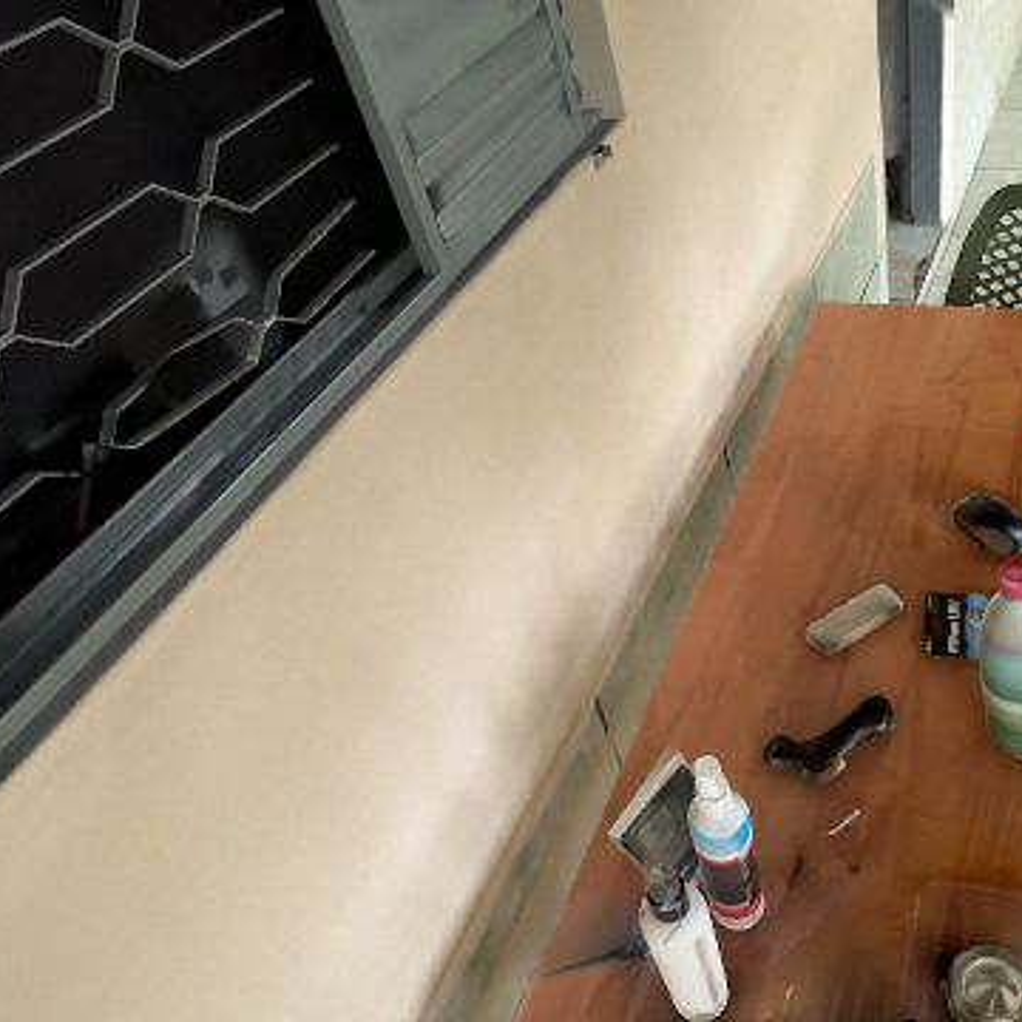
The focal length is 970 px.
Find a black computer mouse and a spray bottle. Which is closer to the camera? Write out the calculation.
Black computer mouse: pixel (1003, 526), depth ≈ 103.8 cm
Spray bottle: pixel (722, 838), depth ≈ 70.3 cm
Compare the depths: 70.3 < 103.8
Closer to the camera: spray bottle
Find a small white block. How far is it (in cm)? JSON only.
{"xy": [850, 625], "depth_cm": 99.5}
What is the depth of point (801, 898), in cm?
81.6
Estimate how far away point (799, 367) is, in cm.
136.4
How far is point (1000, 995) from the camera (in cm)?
71.7
